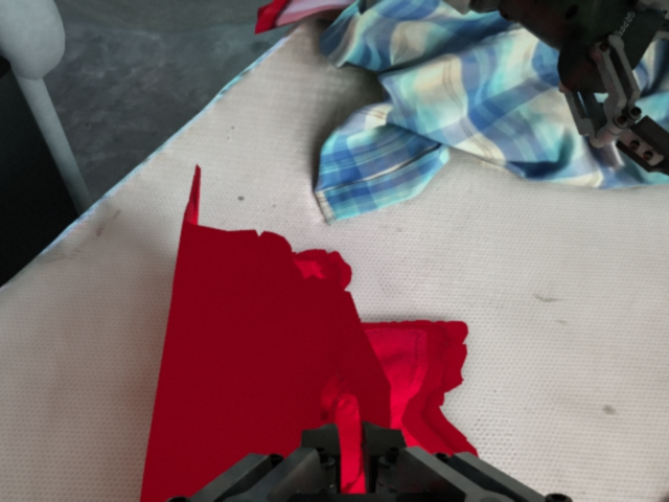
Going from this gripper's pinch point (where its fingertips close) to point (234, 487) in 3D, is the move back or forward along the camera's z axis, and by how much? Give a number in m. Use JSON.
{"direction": "back", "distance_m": 0.100}

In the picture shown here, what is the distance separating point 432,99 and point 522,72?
0.085 m

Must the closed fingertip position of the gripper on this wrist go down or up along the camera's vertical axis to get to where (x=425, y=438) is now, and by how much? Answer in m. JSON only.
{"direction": "down", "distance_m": 0.052}

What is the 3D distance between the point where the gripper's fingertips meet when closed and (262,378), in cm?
4.8

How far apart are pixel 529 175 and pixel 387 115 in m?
0.134

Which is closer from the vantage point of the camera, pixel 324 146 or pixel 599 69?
pixel 599 69

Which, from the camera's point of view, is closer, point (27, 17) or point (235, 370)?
point (235, 370)

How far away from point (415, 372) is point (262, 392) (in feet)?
0.521

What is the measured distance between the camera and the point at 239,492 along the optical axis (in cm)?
13.0

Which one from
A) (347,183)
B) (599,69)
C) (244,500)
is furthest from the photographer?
(347,183)

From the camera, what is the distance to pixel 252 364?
0.260m

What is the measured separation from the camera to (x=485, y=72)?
482mm

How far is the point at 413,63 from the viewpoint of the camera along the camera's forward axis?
49.1 centimetres

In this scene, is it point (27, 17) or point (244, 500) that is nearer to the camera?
point (244, 500)

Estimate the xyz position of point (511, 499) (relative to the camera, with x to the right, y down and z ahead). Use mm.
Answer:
(38, 53, 119)

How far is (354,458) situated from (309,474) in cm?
7.2

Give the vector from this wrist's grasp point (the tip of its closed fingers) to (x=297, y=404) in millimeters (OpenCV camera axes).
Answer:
(-21, -4, 14)

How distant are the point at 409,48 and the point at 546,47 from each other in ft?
0.396

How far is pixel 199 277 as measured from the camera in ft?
0.995

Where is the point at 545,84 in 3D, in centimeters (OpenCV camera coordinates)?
(18.1, -14.3, 47.8)

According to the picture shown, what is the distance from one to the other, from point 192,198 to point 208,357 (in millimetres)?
126

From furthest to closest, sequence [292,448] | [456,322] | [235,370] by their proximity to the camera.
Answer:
[456,322] > [235,370] > [292,448]

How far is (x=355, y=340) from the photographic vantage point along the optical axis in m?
0.242

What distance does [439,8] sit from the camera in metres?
0.497

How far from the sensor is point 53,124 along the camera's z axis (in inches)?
20.01

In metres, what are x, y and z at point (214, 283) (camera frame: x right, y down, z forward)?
(-0.063, 0.018, 0.296)

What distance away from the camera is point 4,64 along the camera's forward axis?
41.6 centimetres
